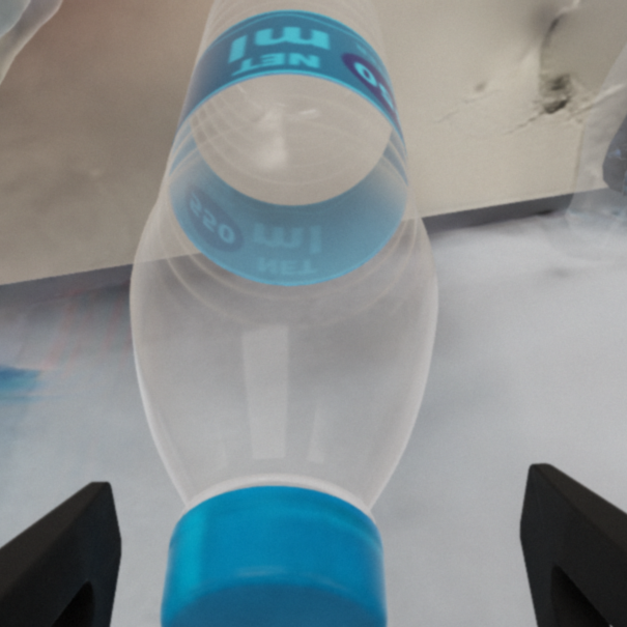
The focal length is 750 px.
Quick one: fingertip distance to the point at (473, 380)? Reply in plain English.
Roughly 17.0 centimetres.

